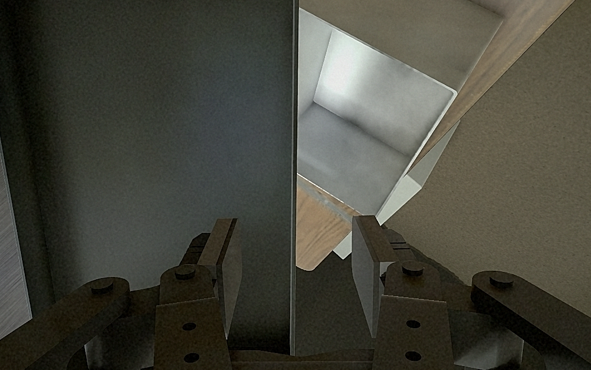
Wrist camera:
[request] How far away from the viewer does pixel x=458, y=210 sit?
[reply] 1800 millimeters
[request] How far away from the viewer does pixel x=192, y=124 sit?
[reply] 191 millimeters
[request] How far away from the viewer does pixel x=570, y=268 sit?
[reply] 1700 millimeters
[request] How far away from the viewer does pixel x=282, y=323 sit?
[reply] 223 millimeters
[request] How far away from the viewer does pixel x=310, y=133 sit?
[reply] 427 millimeters
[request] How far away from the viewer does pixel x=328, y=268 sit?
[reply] 1961 millimeters
